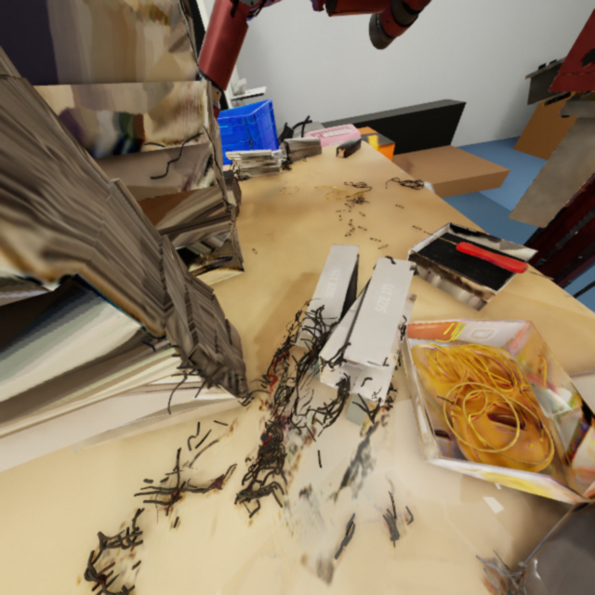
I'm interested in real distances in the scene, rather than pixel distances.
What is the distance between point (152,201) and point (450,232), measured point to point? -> I get 38.0 centimetres.
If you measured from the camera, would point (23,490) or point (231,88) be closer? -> Point (23,490), by the look of it.
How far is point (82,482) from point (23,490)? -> Just about 5.5 centimetres.
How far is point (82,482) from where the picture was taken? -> 17.0 centimetres from the camera.
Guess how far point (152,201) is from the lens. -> It's 19.2 centimetres away.
